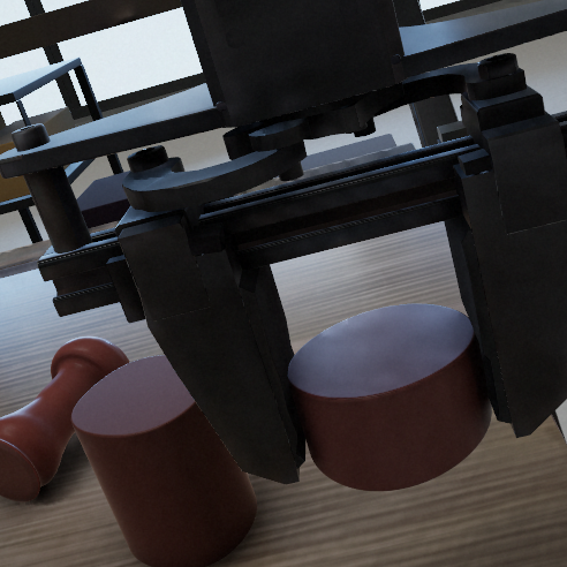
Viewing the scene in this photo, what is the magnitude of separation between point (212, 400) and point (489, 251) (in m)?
0.05

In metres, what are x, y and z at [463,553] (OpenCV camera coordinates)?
(0.039, 0.058, 0.173)

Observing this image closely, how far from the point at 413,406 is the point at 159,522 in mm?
88

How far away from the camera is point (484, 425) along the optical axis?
0.14 m

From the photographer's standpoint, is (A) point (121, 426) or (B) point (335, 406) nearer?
(B) point (335, 406)

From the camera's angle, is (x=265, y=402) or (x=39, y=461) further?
(x=39, y=461)

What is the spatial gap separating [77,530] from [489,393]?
0.435 ft

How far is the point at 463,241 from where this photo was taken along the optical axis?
122 millimetres

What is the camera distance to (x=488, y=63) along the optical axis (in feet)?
0.40

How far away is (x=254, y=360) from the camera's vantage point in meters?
0.13

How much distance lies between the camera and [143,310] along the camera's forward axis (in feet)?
0.44

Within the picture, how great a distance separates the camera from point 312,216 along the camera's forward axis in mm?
132

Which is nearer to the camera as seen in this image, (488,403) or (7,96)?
(488,403)

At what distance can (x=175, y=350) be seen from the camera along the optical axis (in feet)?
0.43

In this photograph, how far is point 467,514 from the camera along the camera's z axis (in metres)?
0.18

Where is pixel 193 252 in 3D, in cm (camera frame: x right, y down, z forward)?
(-1.4, -0.5, 12.3)

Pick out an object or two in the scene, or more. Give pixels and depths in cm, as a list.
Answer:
- red disc (382, 363): 13.7 cm
- red knobbed rod (8, 451): 23.4 cm

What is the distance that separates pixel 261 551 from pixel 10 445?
0.274ft
